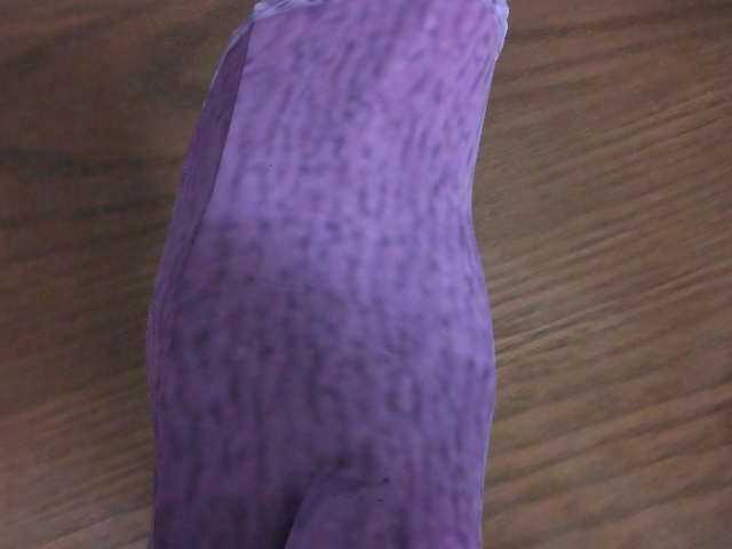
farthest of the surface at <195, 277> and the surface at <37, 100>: the surface at <37, 100>
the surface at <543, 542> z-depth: 312 mm
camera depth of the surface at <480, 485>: 105 mm
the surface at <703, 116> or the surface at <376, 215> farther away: the surface at <703, 116>
